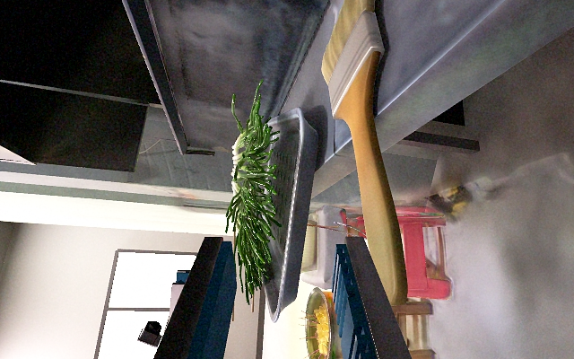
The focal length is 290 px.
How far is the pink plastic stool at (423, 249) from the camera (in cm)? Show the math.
Actual size ≈ 29.9 cm
Edges: (421, 215), (428, 298)
Size in pixels = sqrt((428 - 421)^2 + (298 - 215)^2) = 83 px
Distance from the camera = focal length * actual size / size in pixels = 290 * 29.9 / 83 = 104.5 cm
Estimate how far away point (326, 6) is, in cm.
27.6
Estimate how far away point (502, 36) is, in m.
0.100
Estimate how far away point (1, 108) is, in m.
0.709
